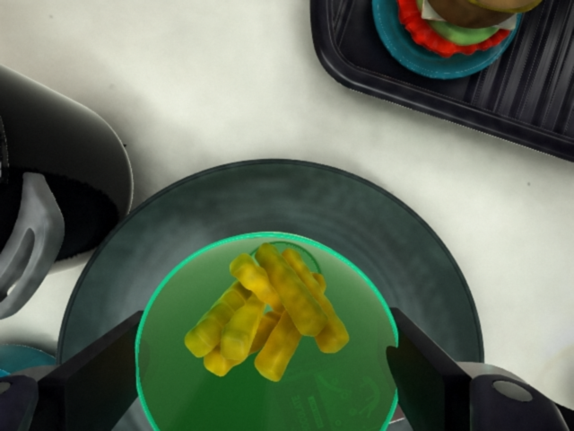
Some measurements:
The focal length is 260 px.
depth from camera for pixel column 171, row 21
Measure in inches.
7.0

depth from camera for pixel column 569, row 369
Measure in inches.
7.7

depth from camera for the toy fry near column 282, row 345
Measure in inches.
4.5

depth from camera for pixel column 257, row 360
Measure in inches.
4.4

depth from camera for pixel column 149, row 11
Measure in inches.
7.0

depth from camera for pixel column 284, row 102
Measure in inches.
7.2

